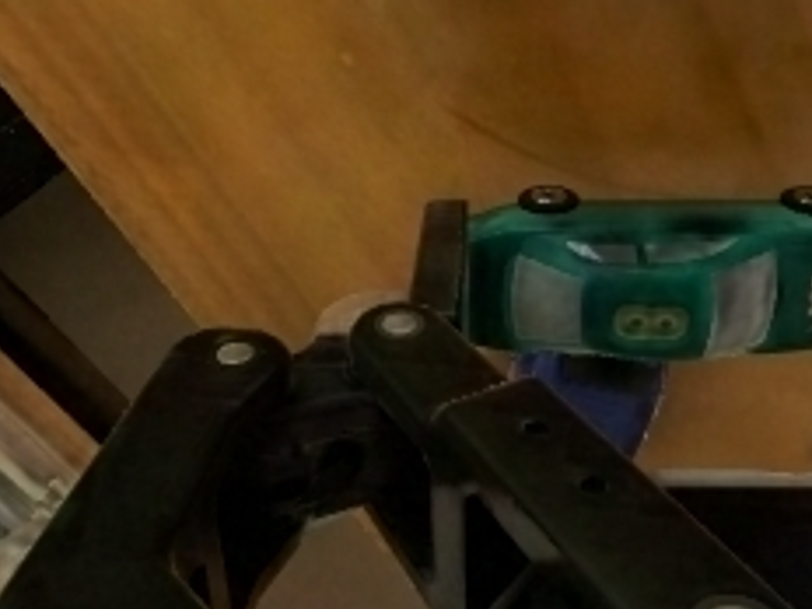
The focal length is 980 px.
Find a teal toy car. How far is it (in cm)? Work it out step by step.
Position in the image: (694, 260)
Opposite edges: (684, 200), (684, 360)
Size in pixels = 360 − 200 = 160 px
True size ≈ 2.4 cm
Depth = focal length × true size ÷ size in pixels = 980 × 2.4 ÷ 160 = 14.7 cm
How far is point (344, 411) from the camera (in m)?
0.112
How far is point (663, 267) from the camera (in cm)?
14.2
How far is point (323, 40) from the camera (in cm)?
18.9
